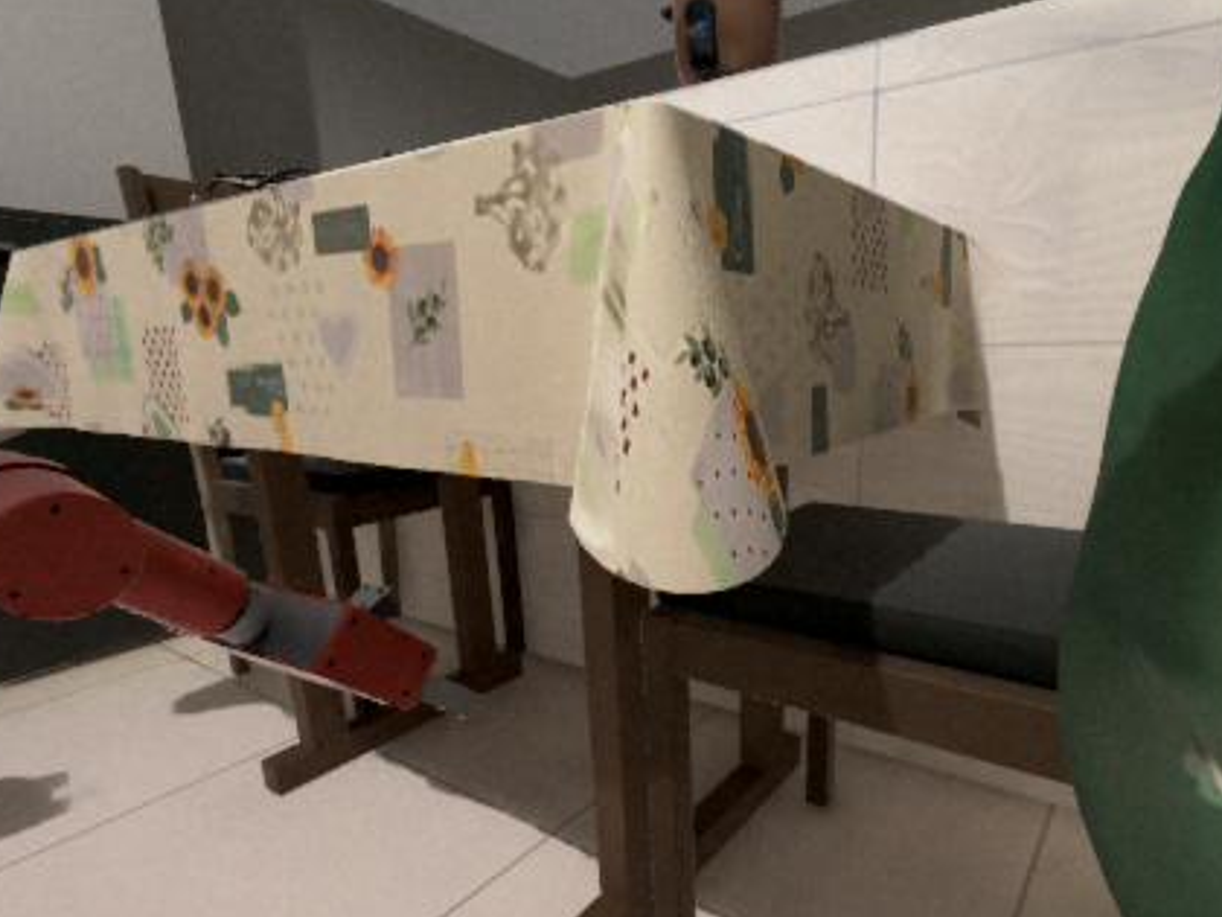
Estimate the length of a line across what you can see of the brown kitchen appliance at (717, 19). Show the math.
True size ≈ 16.6 cm
Endpoints: (672, 31), (782, 3)
Size in the image = √((782 - 672)² + (31 - 3)²) = 114 px
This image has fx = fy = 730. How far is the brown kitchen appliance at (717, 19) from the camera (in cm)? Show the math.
Depth = focal length × true size / size in the image = 730 × 16.6 / 114 = 106.3 cm
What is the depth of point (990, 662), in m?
0.509
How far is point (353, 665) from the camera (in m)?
0.417
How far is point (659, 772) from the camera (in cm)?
68.5
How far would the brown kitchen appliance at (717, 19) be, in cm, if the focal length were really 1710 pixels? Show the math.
Depth = focal length × true size / size in the image = 1710 × 16.6 / 114 = 249.0 cm
